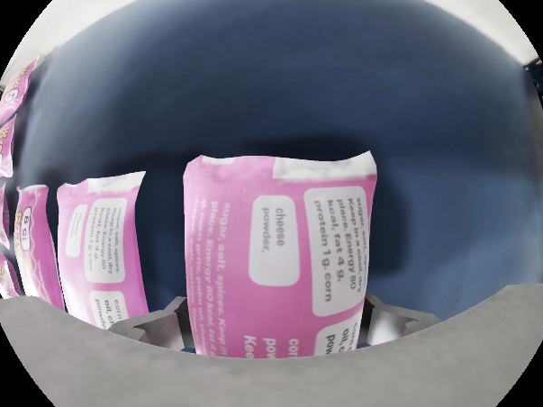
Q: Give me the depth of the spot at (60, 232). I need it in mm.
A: around 70 mm
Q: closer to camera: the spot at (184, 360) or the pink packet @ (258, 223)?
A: the spot at (184, 360)
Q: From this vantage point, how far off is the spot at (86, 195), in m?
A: around 0.080 m
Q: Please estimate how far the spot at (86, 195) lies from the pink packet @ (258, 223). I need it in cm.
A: around 9.8 cm
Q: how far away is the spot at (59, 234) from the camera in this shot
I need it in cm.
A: around 7.0 cm
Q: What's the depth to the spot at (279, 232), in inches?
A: around 2.3 in
